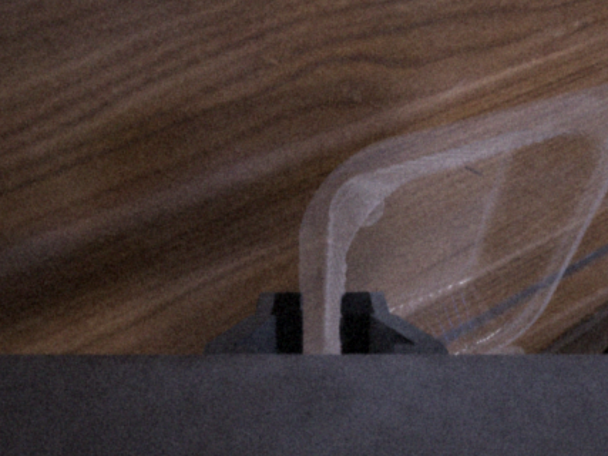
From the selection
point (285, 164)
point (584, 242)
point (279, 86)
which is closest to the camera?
point (279, 86)

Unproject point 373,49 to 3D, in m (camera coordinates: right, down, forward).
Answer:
(0.031, -0.079, 0.191)

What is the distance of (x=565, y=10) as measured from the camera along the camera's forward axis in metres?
0.227

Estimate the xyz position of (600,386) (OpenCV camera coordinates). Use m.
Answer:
(0.060, 0.032, 0.088)

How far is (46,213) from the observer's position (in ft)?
0.565

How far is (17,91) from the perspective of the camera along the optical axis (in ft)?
0.473

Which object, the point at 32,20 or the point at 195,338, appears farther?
the point at 195,338

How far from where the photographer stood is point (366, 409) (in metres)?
0.083

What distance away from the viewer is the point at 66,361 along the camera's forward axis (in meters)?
0.097

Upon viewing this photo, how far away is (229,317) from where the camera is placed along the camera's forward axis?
25.5 cm

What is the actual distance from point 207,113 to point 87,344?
0.133 meters

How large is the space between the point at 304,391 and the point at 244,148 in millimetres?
129

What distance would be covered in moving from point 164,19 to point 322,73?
0.068 meters

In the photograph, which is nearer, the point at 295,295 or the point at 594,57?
the point at 295,295

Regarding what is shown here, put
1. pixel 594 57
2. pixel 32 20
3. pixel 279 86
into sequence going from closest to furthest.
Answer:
pixel 32 20 < pixel 279 86 < pixel 594 57

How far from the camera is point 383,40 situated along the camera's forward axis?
0.627 ft

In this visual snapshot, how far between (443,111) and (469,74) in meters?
0.022

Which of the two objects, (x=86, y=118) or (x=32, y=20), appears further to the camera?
(x=86, y=118)

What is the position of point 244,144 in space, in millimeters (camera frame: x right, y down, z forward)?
(-26, -37, 192)

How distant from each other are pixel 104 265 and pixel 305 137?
10.9cm

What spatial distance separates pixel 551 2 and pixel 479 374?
0.214 m

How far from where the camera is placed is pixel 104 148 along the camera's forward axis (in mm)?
167

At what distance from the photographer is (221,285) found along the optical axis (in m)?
0.237
